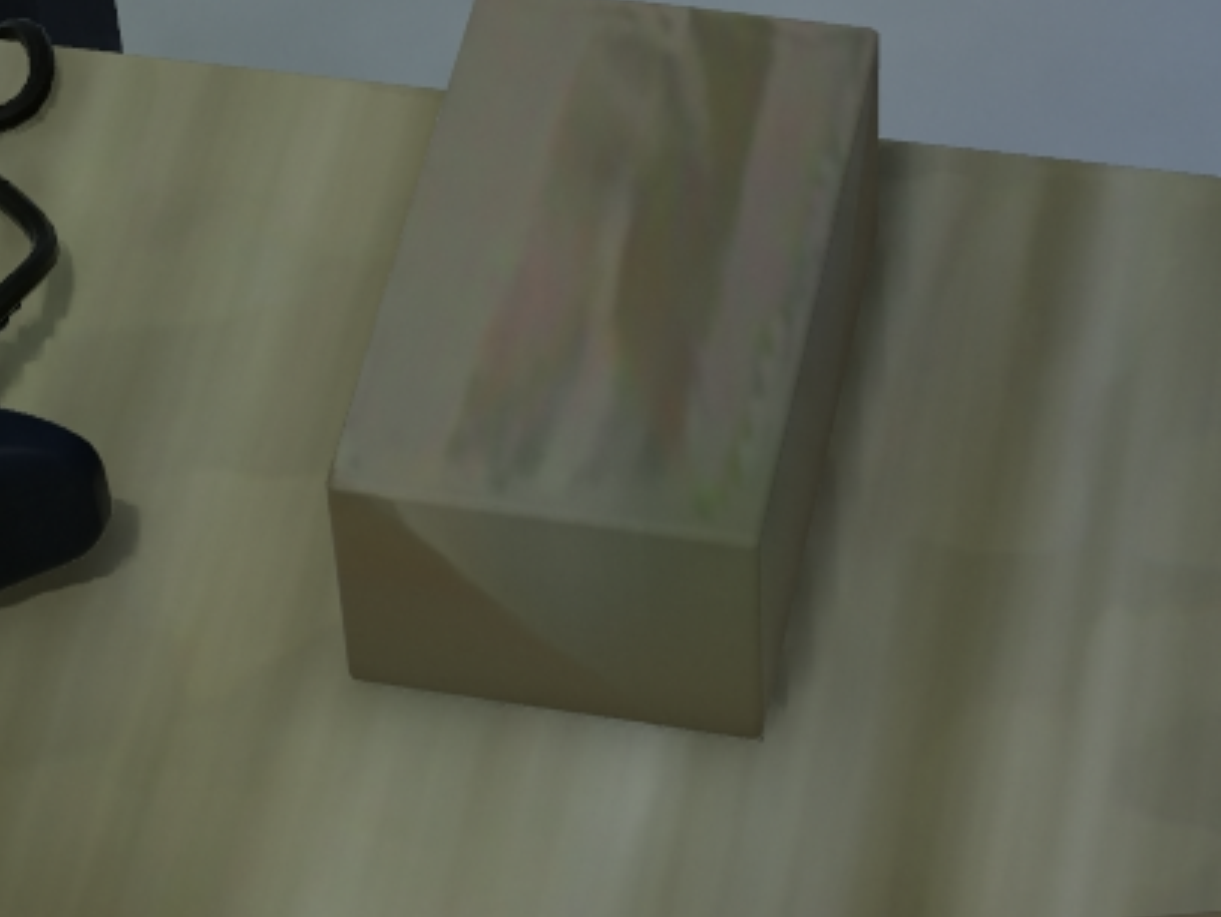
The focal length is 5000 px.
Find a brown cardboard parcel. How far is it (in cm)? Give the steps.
Pixel: (675, 160)
Opposite edges: (522, 703), (682, 6)
Size in the image = √((682 - 522)² + (703 - 6)²) = 715 px
True size ≈ 14.2 cm
Depth = focal length · true size / size in the image = 5000 · 14.2 / 715 = 99.3 cm
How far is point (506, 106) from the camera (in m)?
0.96
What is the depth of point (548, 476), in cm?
90.2
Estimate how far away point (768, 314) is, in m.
0.92
